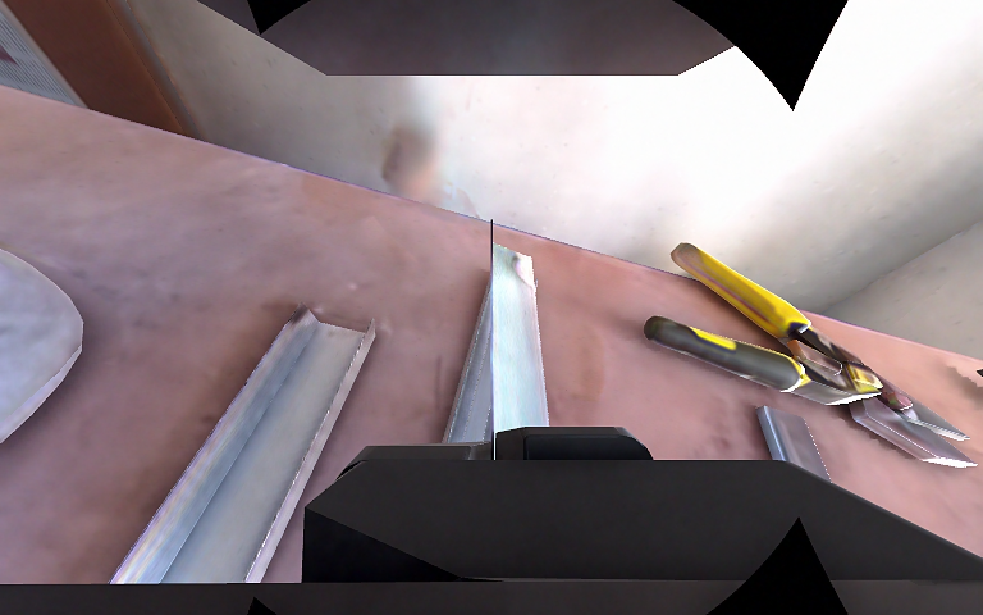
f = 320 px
how far the long silver channel at pixel 255,497 from gripper fingers
No need to be exact. Tell me briefly.
About 13 centimetres from the long silver channel at pixel 255,497.
